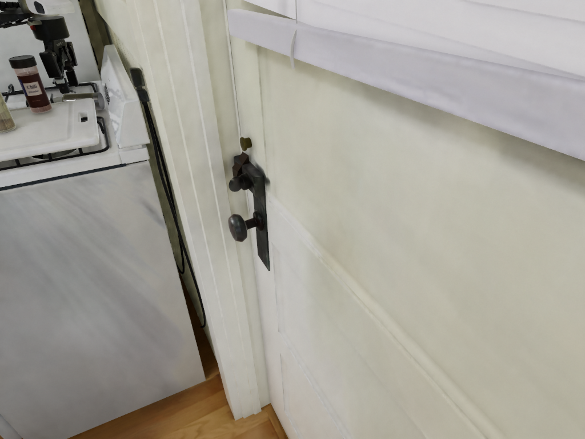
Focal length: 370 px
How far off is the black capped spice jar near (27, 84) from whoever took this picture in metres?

0.839

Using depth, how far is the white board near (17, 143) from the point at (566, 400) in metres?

0.918

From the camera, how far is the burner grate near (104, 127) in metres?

0.913

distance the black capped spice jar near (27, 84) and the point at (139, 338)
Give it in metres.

0.720

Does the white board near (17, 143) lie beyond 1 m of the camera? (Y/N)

N

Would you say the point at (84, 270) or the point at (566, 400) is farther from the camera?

point at (84, 270)

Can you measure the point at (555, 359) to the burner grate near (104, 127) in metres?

0.971

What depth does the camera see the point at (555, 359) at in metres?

0.259

